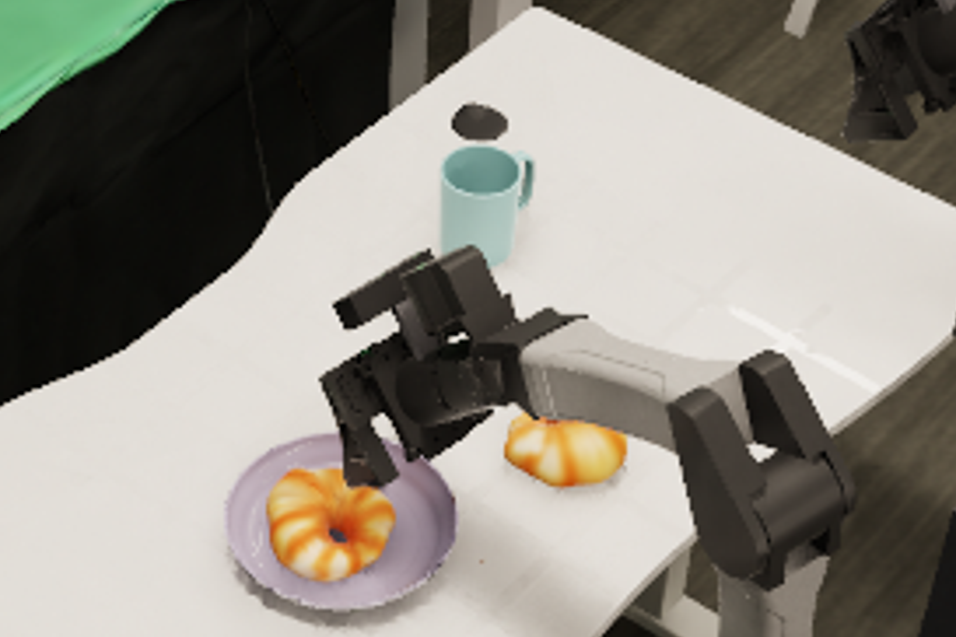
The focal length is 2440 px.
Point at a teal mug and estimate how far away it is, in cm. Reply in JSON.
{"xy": [488, 183], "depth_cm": 232.6}
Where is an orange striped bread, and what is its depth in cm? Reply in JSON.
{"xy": [330, 505], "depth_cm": 204.5}
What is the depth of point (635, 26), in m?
3.78
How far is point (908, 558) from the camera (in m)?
3.01
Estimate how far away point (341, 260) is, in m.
2.32
